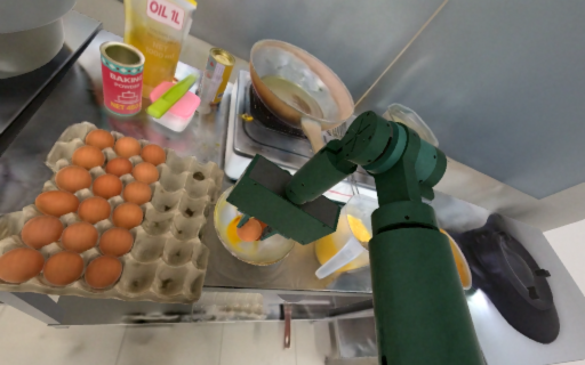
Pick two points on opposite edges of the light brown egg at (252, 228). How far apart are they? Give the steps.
Physical size: about 4.6 cm
Edge pixels: (240, 238), (260, 223)
Apparent size = sqrt((260 - 240)^2 + (238 - 223)^2) = 25 px
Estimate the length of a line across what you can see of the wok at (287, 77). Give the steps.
Physical size: about 30.0 cm
Edge pixels: (253, 45), (338, 125)
Apparent size = sqrt((338 - 253)^2 + (125 - 45)^2) = 117 px
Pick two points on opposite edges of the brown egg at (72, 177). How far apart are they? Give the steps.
Physical size: about 4.2 cm
Edge pixels: (68, 166), (77, 190)
Apparent size = sqrt((77 - 68)^2 + (190 - 166)^2) = 26 px
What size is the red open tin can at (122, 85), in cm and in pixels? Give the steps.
Physical size: about 15.4 cm
Edge pixels: (122, 42), (122, 116)
Apparent size = 116 - 42 = 74 px
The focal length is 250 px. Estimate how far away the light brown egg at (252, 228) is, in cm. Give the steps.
Distance = focal length * physical size / apparent size = 250 * 4.6 / 25 = 46.0 cm
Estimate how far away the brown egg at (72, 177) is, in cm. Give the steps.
Distance = focal length * physical size / apparent size = 250 * 4.2 / 26 = 40.4 cm
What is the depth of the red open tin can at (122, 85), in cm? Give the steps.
Distance = focal length * physical size / apparent size = 250 * 15.4 / 74 = 52.0 cm
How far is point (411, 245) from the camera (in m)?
0.17
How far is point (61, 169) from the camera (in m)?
0.41
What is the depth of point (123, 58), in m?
0.53
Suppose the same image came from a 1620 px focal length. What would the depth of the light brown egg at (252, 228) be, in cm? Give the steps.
Distance = focal length * physical size / apparent size = 1620 * 4.6 / 25 = 298.1 cm
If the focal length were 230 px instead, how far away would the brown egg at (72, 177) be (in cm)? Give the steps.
Distance = focal length * physical size / apparent size = 230 * 4.2 / 26 = 37.2 cm
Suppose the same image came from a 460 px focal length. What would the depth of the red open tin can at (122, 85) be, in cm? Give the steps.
Distance = focal length * physical size / apparent size = 460 * 15.4 / 74 = 95.7 cm
